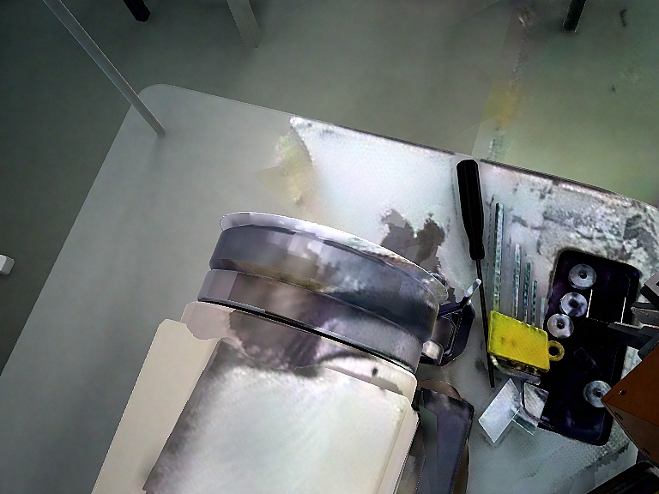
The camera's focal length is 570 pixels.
extra camera distance the dark grey lever @ x=452, y=435 compared to the sewing machine handwheel @ x=405, y=304 = 141 mm
the black screwdriver @ x=464, y=178 range from camera = 528 mm
the flat silvery-white sheet @ x=510, y=408 z-depth = 475 mm
depth at the surface at x=518, y=241 = 520 mm
the surface at x=587, y=277 distance to camera = 506 mm
the surface at x=542, y=145 z-depth = 1395 mm
